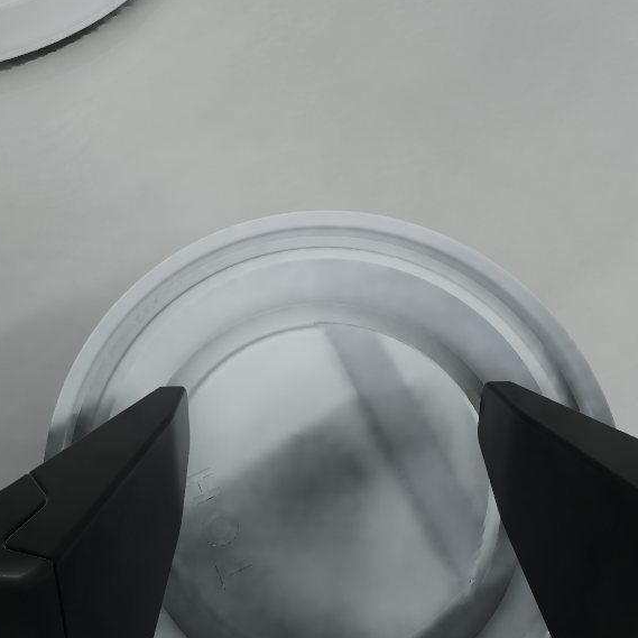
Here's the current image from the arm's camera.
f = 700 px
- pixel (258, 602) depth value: 0.12 metres.
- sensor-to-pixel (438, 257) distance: 0.13 metres.
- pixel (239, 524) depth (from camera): 0.12 metres.
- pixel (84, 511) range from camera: 0.07 metres.
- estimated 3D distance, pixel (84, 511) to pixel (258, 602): 0.06 metres.
